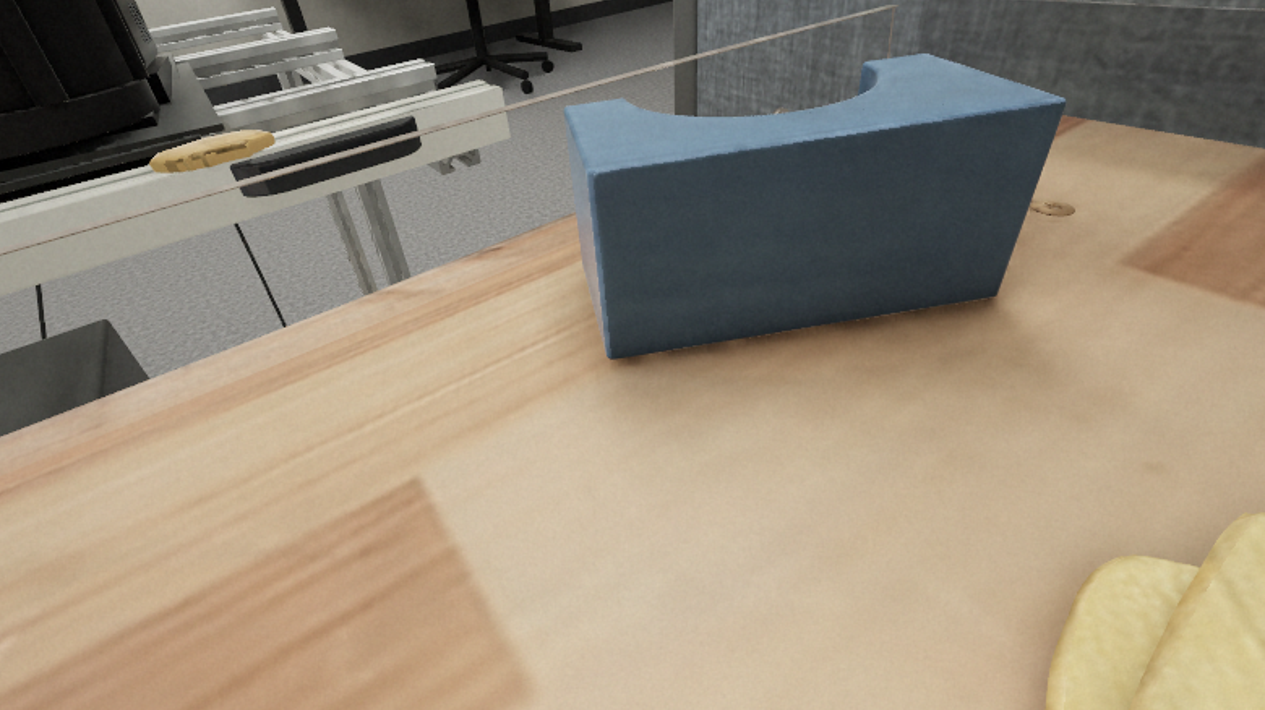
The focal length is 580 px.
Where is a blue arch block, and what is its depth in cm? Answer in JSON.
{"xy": [954, 203], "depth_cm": 7.9}
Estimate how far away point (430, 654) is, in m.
0.06
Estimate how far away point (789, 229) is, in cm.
7.8
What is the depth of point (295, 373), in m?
0.09
